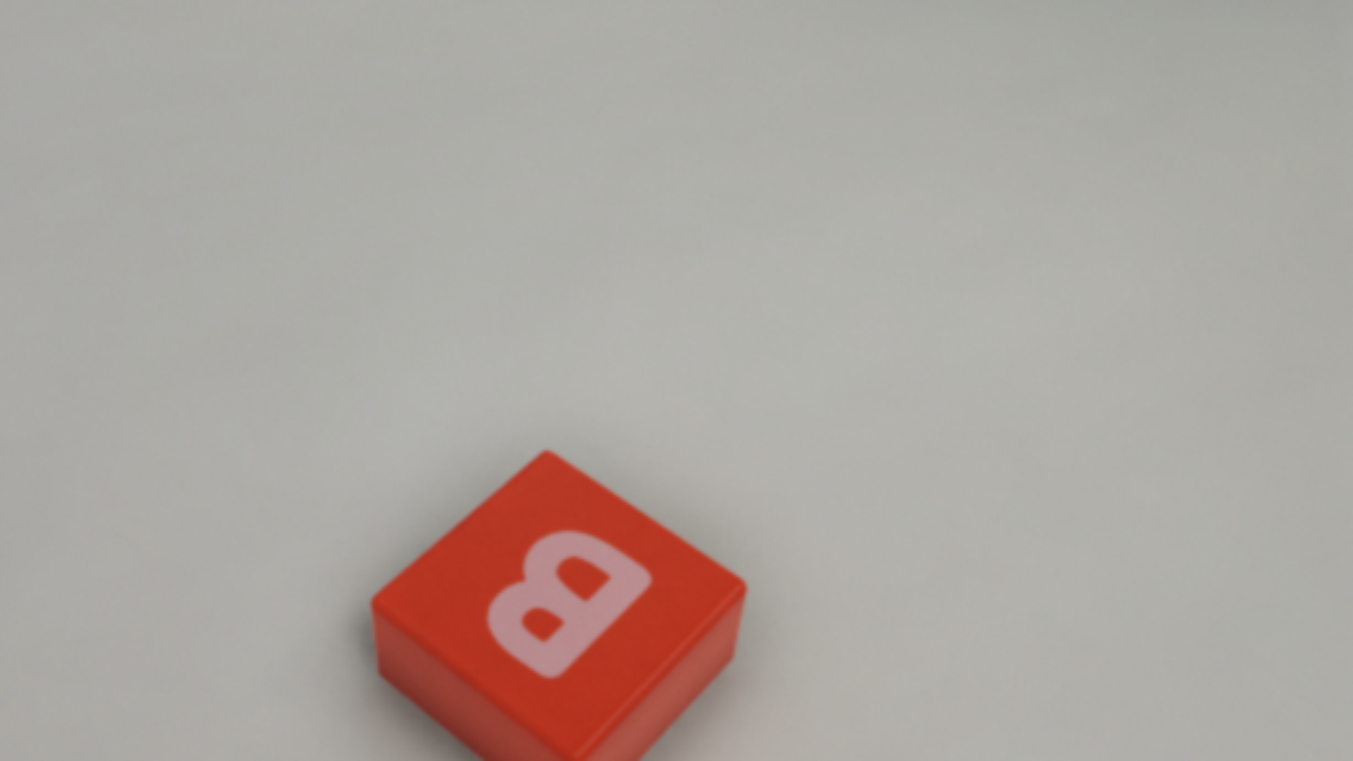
- What's the minimum gripper opening that fits around the red block seen at (567, 694), in mm?
= 32
